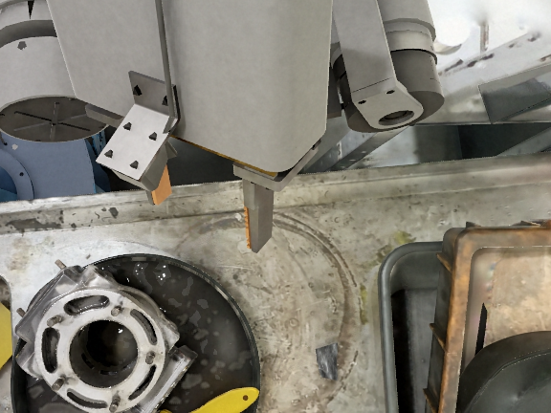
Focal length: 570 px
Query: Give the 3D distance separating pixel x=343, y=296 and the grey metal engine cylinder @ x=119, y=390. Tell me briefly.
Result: Somewhere around 11.5 inches.
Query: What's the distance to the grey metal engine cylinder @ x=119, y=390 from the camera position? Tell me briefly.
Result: 21.8 inches from the camera.
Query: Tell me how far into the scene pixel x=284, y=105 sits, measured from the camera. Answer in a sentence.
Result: The camera is 9.0 inches from pixel x=284, y=105.
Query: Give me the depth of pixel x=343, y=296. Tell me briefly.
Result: Close to 27.8 inches.
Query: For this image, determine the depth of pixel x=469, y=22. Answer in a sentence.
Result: It's 26.2 inches away.
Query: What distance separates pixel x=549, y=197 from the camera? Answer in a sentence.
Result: The camera is 29.6 inches from pixel x=549, y=197.
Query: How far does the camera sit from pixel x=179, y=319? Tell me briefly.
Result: About 25.9 inches from the camera.
